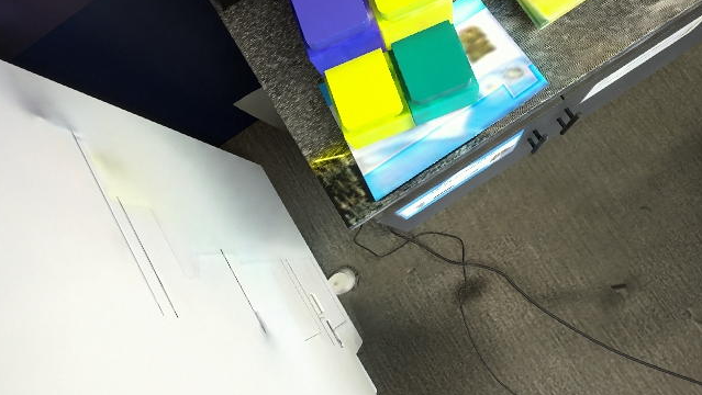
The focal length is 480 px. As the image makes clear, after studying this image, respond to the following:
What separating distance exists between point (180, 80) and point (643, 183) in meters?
1.37

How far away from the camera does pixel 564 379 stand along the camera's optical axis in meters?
1.42

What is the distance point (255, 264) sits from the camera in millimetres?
1107

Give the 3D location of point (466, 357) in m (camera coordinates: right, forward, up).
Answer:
(0.360, 1.481, -0.497)

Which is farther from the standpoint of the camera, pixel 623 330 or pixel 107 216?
pixel 623 330

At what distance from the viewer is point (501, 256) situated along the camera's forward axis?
1485mm

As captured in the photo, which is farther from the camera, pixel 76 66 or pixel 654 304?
pixel 654 304

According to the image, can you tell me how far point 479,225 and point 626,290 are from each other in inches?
18.52

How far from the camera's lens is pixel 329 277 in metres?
1.58

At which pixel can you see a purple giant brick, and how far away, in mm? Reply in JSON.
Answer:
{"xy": [332, 30], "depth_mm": 586}

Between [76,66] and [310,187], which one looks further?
[310,187]

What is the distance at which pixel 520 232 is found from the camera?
147.9 cm

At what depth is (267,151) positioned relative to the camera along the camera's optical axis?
5.514ft

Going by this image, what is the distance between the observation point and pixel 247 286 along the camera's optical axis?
3.296ft

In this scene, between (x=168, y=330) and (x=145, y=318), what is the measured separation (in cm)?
4.3

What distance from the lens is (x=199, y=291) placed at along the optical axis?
829 mm

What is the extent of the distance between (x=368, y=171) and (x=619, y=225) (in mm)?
1067

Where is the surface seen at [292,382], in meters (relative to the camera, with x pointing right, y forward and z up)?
(-0.111, 0.935, -0.357)
